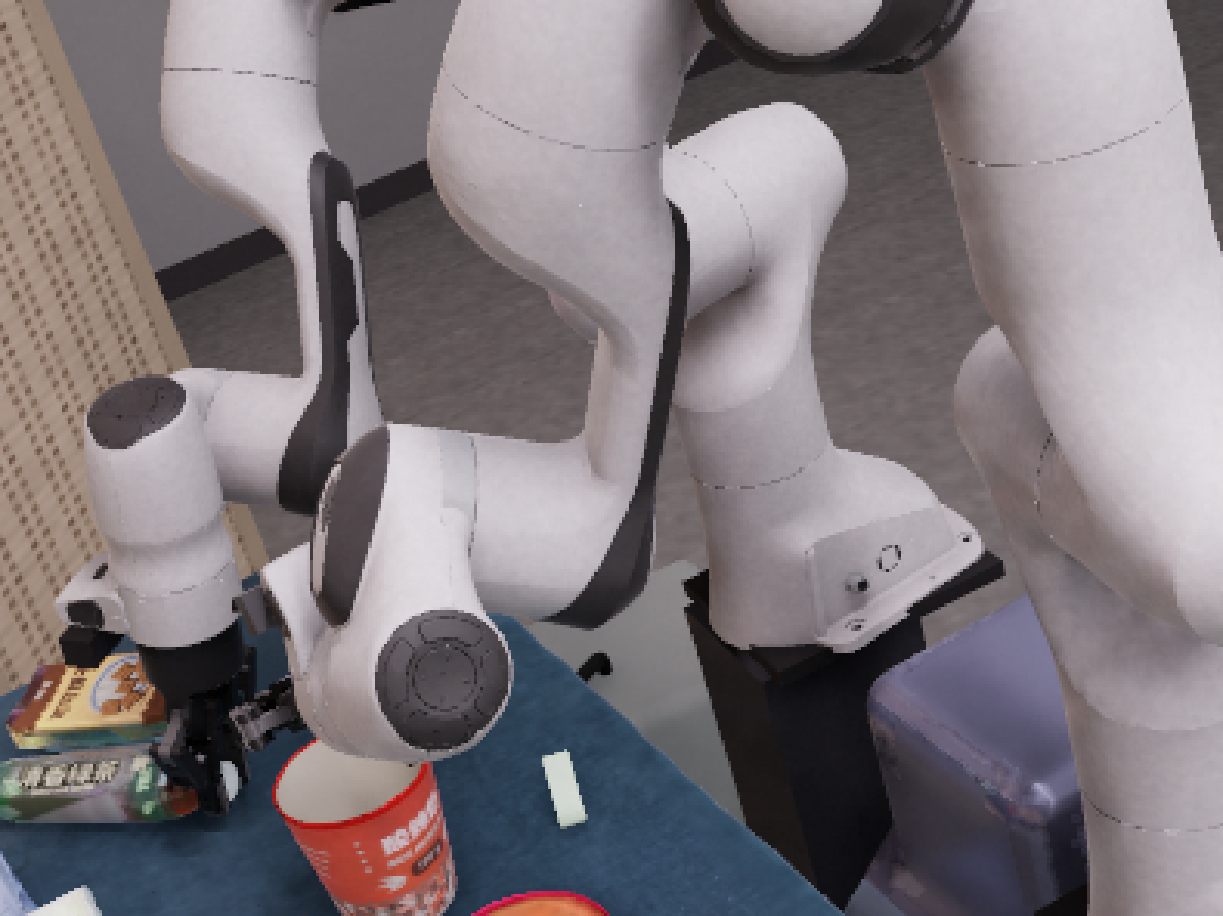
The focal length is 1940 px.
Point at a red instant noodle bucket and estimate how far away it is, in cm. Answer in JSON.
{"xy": [373, 815], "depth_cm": 126.8}
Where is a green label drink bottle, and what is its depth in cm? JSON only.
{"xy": [103, 790], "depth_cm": 149.6}
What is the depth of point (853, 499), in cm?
147.2
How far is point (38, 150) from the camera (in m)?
2.004
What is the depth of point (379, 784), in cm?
137.8
